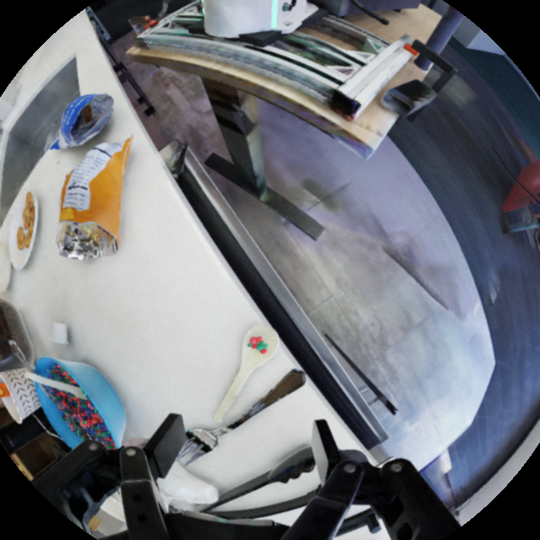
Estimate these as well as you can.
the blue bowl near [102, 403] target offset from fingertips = left 0.181m / down 0.060m / forward 0.063m
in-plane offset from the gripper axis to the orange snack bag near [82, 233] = left 0.238m / up 0.147m
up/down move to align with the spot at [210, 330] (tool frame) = up 0.034m
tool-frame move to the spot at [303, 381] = right 0.050m / down 0.023m / forward 0.108m
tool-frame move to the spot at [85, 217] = left 0.169m / up 0.148m / forward 0.044m
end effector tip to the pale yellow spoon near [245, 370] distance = 0.106m
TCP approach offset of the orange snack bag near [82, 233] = 0.101m
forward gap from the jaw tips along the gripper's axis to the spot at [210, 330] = 0.111m
